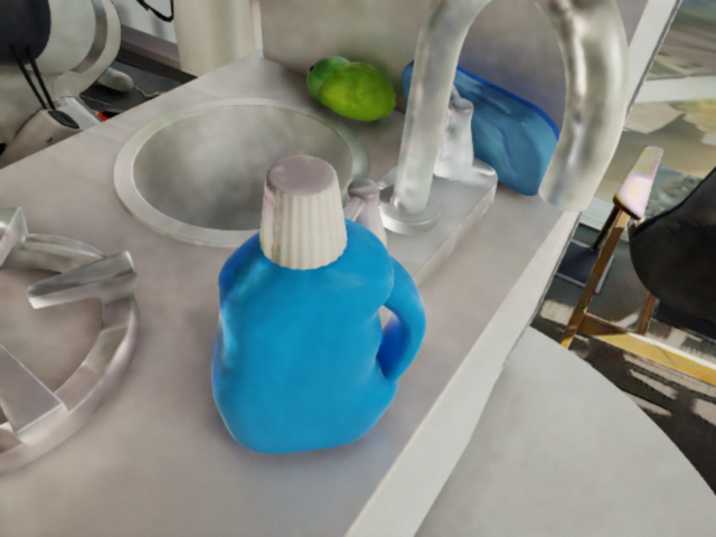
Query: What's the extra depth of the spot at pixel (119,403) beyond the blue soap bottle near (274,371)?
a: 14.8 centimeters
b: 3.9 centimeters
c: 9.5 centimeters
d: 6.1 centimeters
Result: d
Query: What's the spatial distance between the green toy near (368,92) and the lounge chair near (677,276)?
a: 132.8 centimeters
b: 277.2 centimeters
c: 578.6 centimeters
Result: a
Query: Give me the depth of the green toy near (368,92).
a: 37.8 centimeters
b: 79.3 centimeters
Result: a
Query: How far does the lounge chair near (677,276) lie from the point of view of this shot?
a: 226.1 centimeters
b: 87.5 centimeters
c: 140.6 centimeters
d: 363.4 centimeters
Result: c
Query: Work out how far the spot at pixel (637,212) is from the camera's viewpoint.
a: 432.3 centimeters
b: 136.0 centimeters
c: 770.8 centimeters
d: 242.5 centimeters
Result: b
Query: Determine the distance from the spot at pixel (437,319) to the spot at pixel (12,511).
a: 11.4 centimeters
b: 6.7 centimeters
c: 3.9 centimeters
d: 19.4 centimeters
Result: d
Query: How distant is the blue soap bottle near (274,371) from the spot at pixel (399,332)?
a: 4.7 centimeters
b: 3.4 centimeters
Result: a
